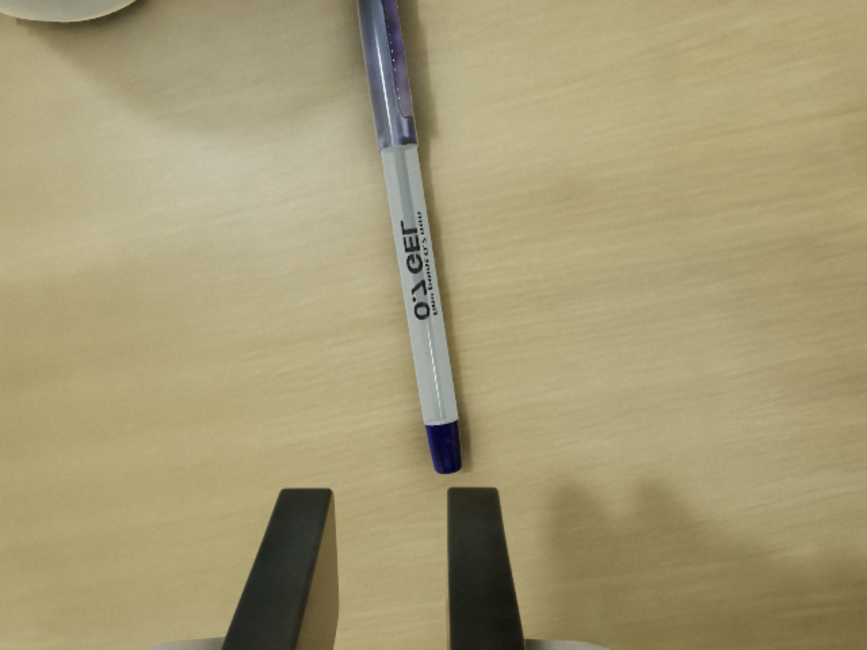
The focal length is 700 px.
1. From the hand camera, give the white pen at pixel (417, 237)'s vertical offset from the gripper centerline.
up: 1.1 inches
2. Is the spot at pixel (408, 378) less than 3 inches from the gripper's fingertips?
no
3. How far off is the spot at pixel (186, 137) from the fingertips in each gripper direction?
left: 2.5 inches, then up: 2.1 inches, then forward: 4.7 inches
4. Side offset from my fingertips to the spot at pixel (226, 528)?
left: 2.2 inches
5. How much more must the gripper move forward for its fingers to be level with the white pen at pixel (417, 237)?
3.9 inches
6. By how much should the gripper move forward to bring its tips level with the spot at pixel (226, 528)?
3.8 inches
